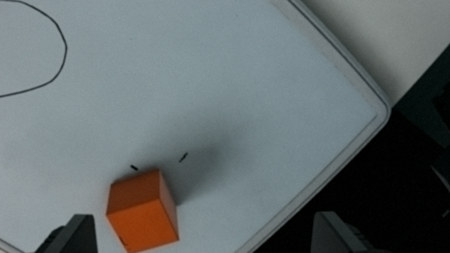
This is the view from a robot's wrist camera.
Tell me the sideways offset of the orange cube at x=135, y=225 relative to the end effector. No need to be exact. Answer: The lateral offset of the orange cube at x=135, y=225 from the gripper fingertips is 6 cm left.
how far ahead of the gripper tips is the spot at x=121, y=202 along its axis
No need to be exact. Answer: Measured along the approach axis, the fingertips are short of the spot at x=121, y=202 by 17 cm.
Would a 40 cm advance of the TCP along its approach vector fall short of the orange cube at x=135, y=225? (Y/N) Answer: N
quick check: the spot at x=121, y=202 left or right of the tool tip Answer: Relative to the gripper, the spot at x=121, y=202 is on the left.
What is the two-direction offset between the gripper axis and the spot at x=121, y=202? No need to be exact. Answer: The in-plane displacement from the gripper axis to the spot at x=121, y=202 amounts to 7 cm left and 5 cm down.
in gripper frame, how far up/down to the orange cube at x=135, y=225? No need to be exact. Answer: The gripper's vertical error to the orange cube at x=135, y=225, expressed in its own frame, is 7 cm down.
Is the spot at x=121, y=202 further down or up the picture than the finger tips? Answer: The spot at x=121, y=202 is further up in the picture.
